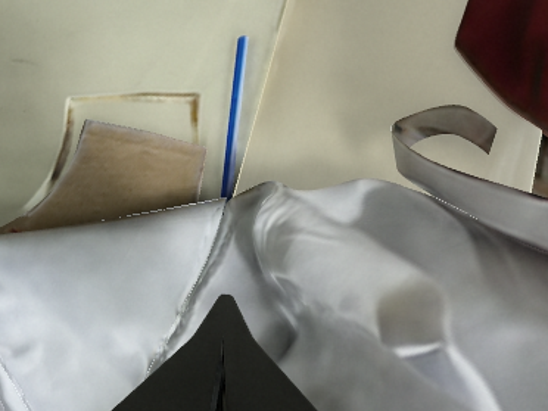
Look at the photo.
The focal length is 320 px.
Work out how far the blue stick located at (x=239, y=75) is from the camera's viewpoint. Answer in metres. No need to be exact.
The blue stick located at (x=239, y=75) has a depth from the camera of 0.18 m.
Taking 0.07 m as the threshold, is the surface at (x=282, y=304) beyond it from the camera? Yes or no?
yes
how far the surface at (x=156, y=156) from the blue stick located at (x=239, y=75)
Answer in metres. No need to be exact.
Straight-line distance, the surface at (x=156, y=156) to the blue stick located at (x=239, y=75): 0.06 m.
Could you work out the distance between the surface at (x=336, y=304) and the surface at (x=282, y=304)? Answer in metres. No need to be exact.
Taking depth into account, the surface at (x=336, y=304) and the surface at (x=282, y=304) are 0.03 m apart.
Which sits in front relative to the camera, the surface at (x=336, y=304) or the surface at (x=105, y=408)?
Depth-wise, of the surface at (x=336, y=304) and the surface at (x=105, y=408), the nearer is the surface at (x=336, y=304).
